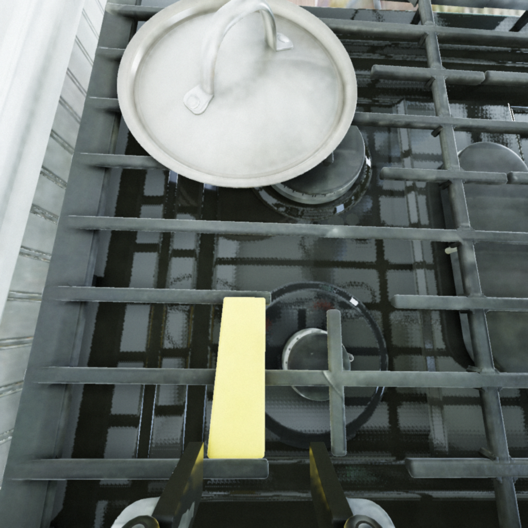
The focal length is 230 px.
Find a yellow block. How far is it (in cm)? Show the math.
Position in the image: (248, 416)
Opposite edges: (215, 377), (264, 378)
Span in the image = sqrt((264 - 215)**2 + (378 - 377)**2) = 49 px
Actual span ~ 2.6 cm
Distance from the camera = focal length * actual span / span in the image = 230 * 2.6 / 49 = 12.2 cm
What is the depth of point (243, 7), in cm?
14.4
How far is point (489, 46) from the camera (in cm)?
26.0
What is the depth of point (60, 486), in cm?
16.2
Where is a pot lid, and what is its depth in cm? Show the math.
Position in the image: (249, 73)
Opposite edges: (117, 94), (357, 94)
Span in the image = 357 - 117 = 240 px
Actual span ~ 19.2 cm
Distance from the camera = focal length * actual span / span in the image = 230 * 19.2 / 240 = 18.4 cm
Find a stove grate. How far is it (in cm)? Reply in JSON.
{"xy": [80, 235], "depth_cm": 16.8}
